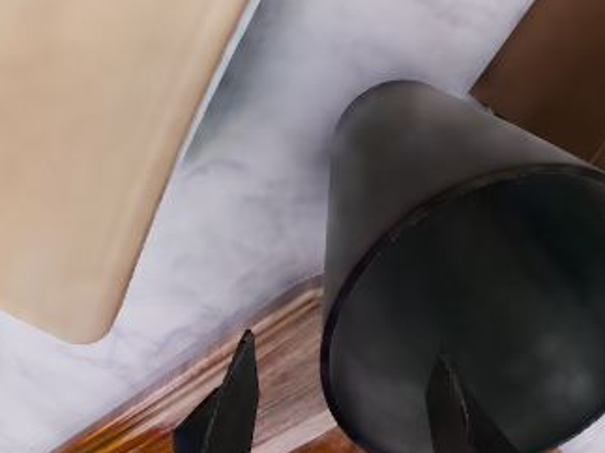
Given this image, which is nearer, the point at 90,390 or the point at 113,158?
the point at 113,158

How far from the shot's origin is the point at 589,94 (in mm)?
157

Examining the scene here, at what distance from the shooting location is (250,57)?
0.794 feet

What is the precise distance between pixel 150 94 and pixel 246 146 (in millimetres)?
154

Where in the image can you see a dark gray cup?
[427,163]

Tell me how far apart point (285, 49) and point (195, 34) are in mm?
146

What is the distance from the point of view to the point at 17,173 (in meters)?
0.114

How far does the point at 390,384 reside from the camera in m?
0.160

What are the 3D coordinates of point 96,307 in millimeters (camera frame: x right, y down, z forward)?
(-52, 21, 129)

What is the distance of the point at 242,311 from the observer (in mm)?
302

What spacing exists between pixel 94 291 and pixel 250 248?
0.522 feet

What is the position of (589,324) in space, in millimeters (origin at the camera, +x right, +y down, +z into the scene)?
(87, 31, 148)

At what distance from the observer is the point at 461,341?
0.604 ft

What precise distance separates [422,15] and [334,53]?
0.045 m

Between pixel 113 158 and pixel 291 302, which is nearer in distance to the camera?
pixel 113 158

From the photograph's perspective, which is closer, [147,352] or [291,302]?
[291,302]

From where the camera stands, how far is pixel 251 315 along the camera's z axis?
29.8 centimetres

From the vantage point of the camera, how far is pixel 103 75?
105mm
